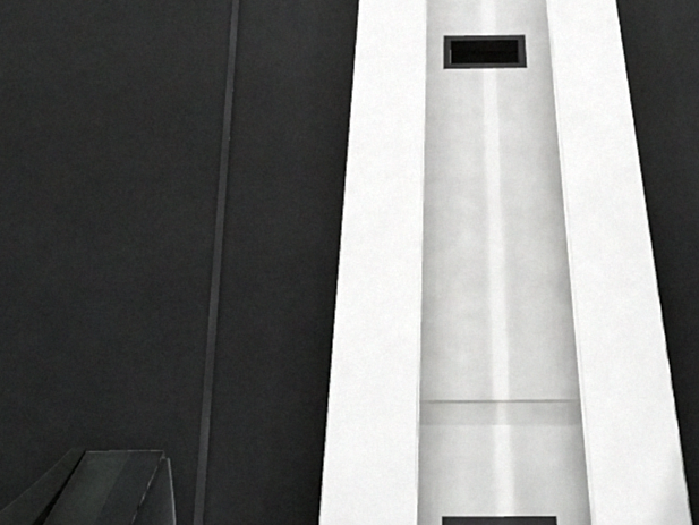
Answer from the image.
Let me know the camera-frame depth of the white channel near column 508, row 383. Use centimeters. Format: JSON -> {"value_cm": 15.1}
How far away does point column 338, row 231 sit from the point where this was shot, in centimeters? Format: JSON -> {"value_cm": 17.7}
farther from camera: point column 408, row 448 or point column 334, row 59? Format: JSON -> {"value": "point column 334, row 59"}
